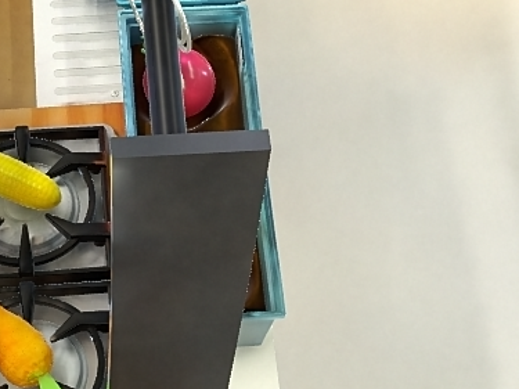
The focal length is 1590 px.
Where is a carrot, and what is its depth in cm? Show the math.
Position in the image: (22, 355)
Endpoints: (2, 374), (49, 347)
Apparent span = √((49 - 2)² + (374 - 347)²) = 54 px
Physical span ≈ 3.9 cm
Depth = focal length × physical span / apparent span = 1590 × 3.9 / 54 = 114.8 cm
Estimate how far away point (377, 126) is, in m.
2.02
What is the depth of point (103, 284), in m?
1.24
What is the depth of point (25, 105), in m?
1.46
